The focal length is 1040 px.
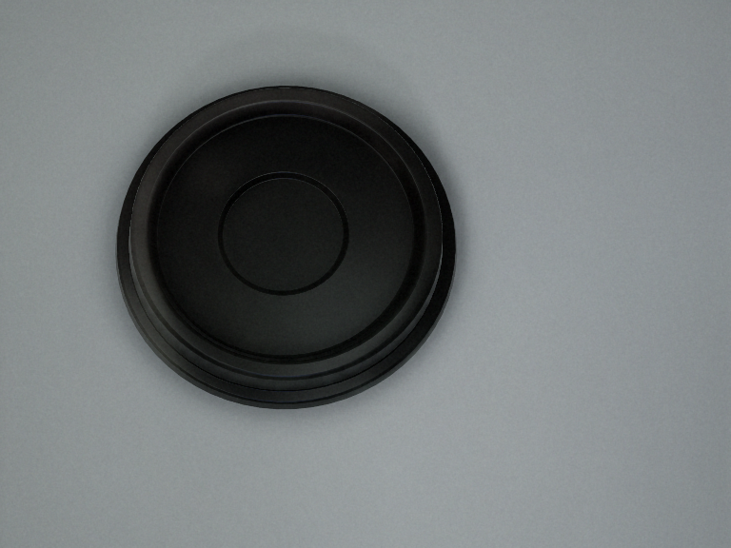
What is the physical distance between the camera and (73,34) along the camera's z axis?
0.882 ft

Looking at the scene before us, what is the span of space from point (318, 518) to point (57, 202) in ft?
0.335

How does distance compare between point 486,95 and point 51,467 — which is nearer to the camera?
point 51,467

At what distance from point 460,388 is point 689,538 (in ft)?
0.221

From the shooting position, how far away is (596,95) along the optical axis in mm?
274

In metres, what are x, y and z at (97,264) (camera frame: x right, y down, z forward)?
(-0.067, -0.002, 0.260)

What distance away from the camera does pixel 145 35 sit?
0.270 m

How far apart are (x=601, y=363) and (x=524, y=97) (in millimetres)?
72

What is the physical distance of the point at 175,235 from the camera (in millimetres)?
247

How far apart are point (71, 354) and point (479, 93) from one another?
0.404 feet

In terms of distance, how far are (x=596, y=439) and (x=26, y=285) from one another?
0.147m

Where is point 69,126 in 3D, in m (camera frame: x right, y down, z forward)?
(-0.076, -0.038, 0.265)

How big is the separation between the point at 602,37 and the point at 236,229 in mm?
111

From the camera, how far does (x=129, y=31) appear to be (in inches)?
10.63

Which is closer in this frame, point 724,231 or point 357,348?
point 357,348

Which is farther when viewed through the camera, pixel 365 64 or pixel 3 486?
pixel 365 64

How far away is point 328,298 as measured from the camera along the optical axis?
246 mm

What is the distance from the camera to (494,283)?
0.265m

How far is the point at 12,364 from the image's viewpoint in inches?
10.04

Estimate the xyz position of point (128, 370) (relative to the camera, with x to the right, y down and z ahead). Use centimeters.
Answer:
(-5.9, 2.4, 25.6)

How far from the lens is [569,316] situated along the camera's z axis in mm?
264
